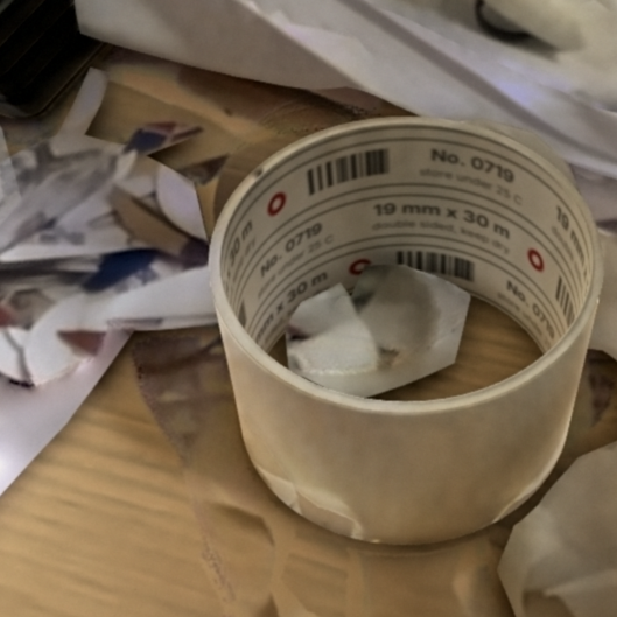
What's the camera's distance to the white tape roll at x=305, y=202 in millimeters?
About 281 mm.
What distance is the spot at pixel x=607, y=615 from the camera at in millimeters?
About 233 mm.
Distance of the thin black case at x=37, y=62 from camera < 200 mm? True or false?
False.
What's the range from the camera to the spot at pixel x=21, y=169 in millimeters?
About 342 mm.
